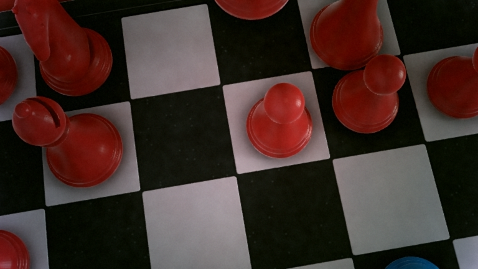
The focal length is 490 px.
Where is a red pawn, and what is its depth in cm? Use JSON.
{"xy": [353, 104], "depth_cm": 10.7}
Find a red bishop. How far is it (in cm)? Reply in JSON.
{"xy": [94, 137], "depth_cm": 10.4}
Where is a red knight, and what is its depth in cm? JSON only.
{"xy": [79, 71], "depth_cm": 10.9}
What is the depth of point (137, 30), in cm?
12.0
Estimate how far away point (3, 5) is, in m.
0.131
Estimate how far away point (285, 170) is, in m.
0.111
